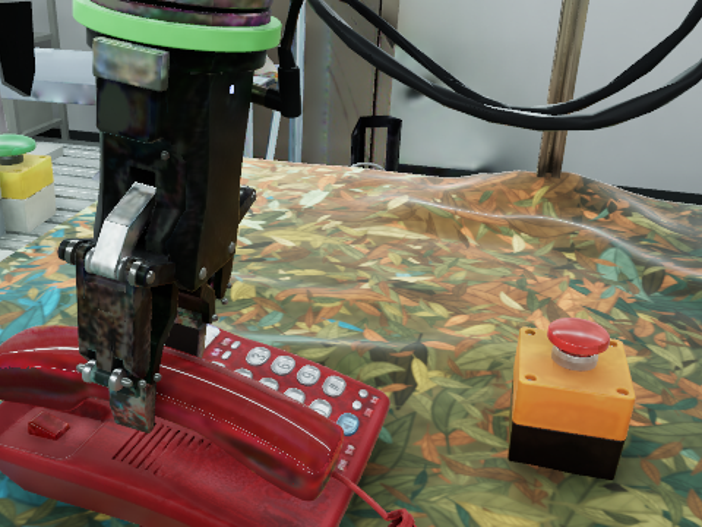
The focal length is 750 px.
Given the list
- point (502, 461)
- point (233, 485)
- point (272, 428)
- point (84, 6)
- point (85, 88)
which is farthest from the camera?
point (85, 88)

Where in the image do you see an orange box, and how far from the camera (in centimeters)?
[559,391], 46.6 centimeters

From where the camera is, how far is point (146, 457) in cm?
41.6

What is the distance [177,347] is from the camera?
16.55 inches

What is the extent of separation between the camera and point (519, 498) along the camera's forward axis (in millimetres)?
463

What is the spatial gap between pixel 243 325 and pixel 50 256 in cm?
24.7

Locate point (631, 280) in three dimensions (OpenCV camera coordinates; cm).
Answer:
(28.9, 1.7, 77.3)

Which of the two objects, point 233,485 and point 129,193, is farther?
point 233,485

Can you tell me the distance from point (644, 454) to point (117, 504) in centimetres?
34.2

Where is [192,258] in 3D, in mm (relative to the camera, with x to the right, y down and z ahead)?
(-71, -2, 336)

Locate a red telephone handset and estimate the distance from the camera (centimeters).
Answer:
(256, 439), 37.2 centimeters

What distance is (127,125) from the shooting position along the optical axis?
0.972ft

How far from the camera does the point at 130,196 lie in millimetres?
324

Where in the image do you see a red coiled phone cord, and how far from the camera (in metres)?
(401,518), 0.368 metres

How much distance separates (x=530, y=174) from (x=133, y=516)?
0.73 metres

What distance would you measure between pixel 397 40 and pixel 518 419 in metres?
0.25

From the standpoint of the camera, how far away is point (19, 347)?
40.7cm

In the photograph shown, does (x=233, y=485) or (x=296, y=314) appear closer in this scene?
(x=233, y=485)

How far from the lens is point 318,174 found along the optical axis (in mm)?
1055

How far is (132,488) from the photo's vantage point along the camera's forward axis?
39.5 cm

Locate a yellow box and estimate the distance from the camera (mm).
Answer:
(29, 193), 811 mm
